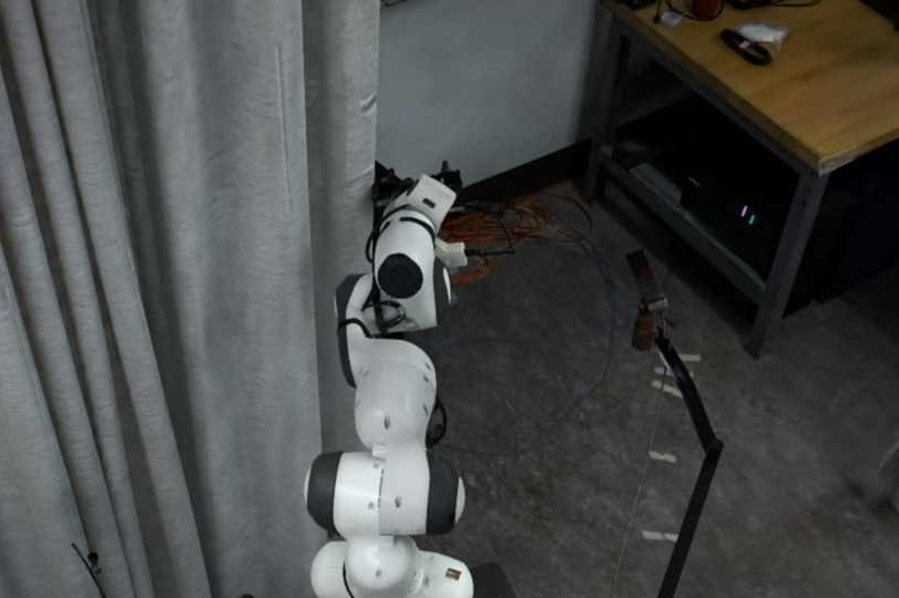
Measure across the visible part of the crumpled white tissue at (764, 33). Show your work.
Real size ~ 12.6 cm
Opposite edges: (740, 25), (782, 39)
Size in pixels = sqrt((782 - 740)**2 + (39 - 25)**2) = 44 px
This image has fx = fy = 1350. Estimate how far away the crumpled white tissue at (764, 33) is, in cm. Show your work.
Distance from the camera = focal length * real size / size in pixels = 1350 * 12.6 / 44 = 386.6 cm
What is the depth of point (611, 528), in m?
3.632
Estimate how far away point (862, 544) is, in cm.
363.0
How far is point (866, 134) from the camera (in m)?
3.556
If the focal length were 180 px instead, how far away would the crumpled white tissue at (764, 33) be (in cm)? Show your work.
Distance from the camera = focal length * real size / size in pixels = 180 * 12.6 / 44 = 51.5 cm
